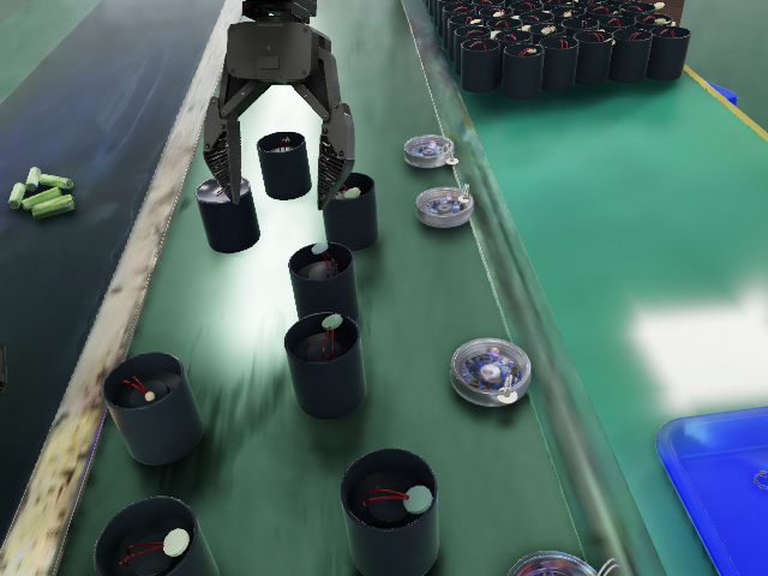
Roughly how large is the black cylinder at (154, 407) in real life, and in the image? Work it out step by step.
Actual size ≈ 9.1 cm
Edges: (131, 357), (179, 458)
Apparent size = sqrt((179 - 131)^2 + (458 - 357)^2) = 112 px
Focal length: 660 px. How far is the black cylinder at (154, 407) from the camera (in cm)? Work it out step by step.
Depth = focal length * actual size / apparent size = 660 * 9.1 / 112 = 53.6 cm
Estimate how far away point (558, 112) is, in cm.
100.4
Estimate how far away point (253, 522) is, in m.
0.49
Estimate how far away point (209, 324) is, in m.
0.67
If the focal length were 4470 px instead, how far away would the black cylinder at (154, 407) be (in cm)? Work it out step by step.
Depth = focal length * actual size / apparent size = 4470 * 9.1 / 112 = 363.2 cm
